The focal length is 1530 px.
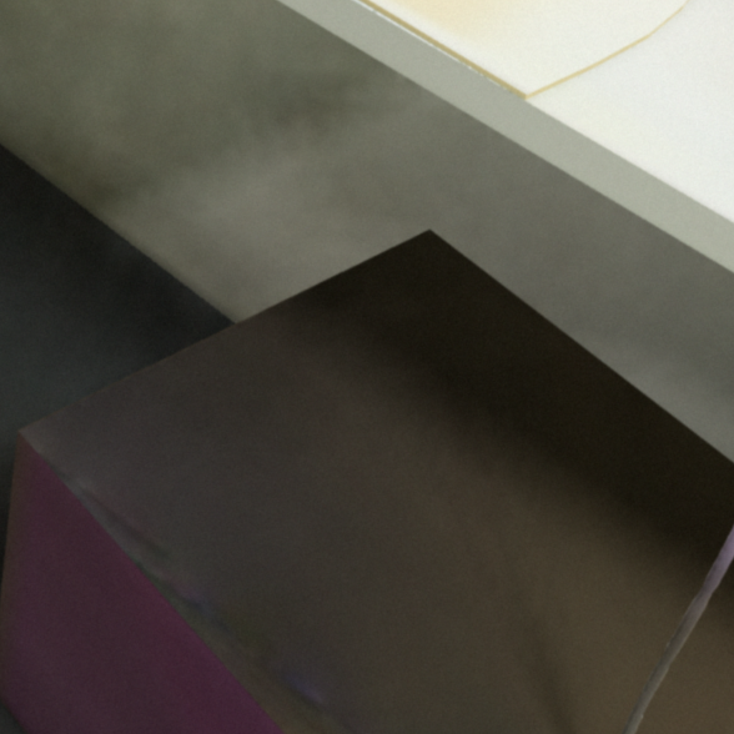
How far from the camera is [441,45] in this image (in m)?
0.842

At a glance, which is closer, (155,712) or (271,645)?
(271,645)

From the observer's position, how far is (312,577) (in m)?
1.095

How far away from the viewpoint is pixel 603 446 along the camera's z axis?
1278 millimetres

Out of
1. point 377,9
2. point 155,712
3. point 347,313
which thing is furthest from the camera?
point 347,313

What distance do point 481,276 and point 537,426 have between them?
7.78 inches

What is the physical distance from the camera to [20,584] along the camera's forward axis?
1.223m

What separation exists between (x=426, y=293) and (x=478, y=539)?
0.969 ft

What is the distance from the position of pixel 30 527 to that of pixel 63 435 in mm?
85

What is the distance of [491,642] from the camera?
108.8cm

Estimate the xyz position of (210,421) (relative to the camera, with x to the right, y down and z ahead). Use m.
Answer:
(-0.122, 0.042, 1.192)

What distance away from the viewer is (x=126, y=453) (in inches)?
45.09

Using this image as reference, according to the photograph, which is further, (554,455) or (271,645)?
(554,455)

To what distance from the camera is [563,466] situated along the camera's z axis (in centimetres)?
124.7

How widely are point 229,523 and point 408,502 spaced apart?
0.146 m

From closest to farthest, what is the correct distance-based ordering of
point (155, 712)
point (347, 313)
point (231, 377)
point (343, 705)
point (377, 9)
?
point (377, 9), point (343, 705), point (155, 712), point (231, 377), point (347, 313)

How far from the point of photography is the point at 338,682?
103.0cm

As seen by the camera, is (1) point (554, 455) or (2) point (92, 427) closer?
(2) point (92, 427)

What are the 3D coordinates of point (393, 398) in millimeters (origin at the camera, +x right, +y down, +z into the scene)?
(22, 26, 1262)

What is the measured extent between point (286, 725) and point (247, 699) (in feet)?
0.112

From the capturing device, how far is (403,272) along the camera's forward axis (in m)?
1.396

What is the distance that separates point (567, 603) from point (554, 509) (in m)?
0.096

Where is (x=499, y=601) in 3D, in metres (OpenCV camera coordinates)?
(0.098, 0.172, 1.119)
